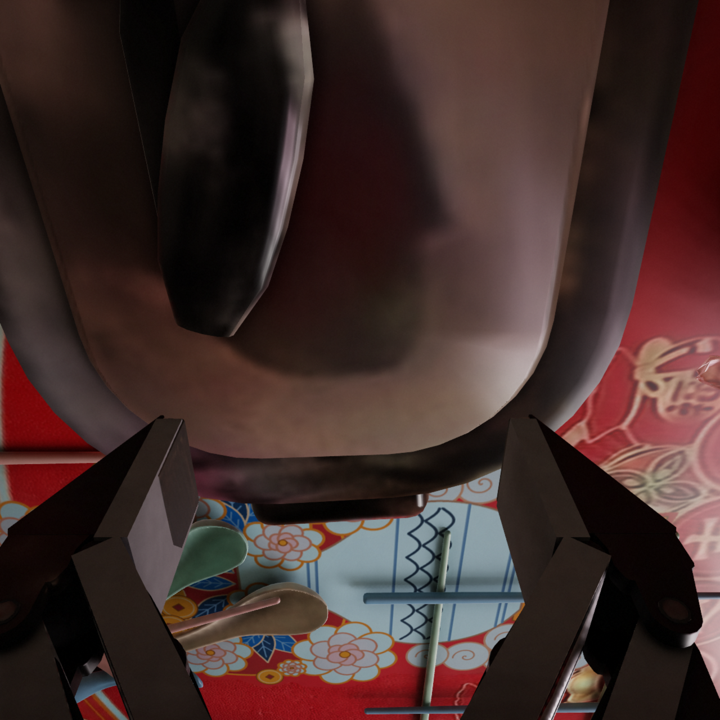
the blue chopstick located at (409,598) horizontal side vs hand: right
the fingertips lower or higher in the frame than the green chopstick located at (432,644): higher
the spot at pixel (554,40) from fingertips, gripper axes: 50 millimetres right, 90 millimetres up, 41 millimetres forward
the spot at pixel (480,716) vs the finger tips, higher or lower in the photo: lower
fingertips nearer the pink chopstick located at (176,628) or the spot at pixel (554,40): the spot at pixel (554,40)
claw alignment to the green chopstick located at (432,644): 52 millimetres right, 262 millimetres down
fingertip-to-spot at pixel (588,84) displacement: 63 millimetres right, 79 millimetres up, 47 millimetres forward
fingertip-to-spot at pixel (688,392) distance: 217 millimetres
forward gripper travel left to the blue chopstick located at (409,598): 115 millimetres
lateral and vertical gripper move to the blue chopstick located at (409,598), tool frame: 33 millimetres right, 208 millimetres down
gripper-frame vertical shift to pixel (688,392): 65 millimetres down
